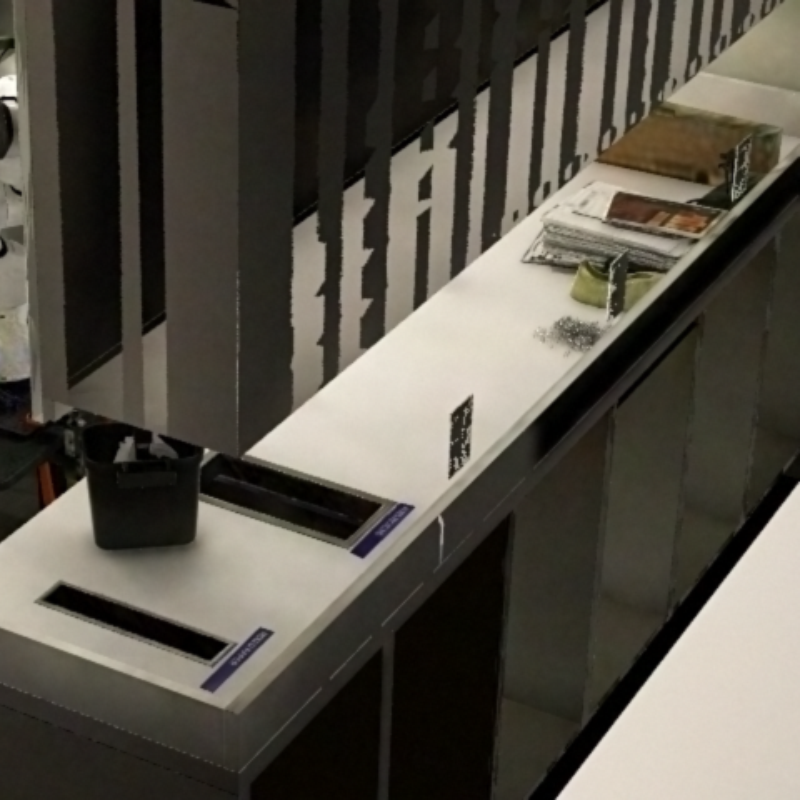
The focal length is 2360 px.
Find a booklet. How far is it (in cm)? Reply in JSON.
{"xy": [622, 202], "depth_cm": 460.0}
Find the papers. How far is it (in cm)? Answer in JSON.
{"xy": [564, 215], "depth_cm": 458.1}
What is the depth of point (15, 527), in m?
5.343
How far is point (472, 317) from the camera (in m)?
4.406
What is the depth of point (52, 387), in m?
3.089
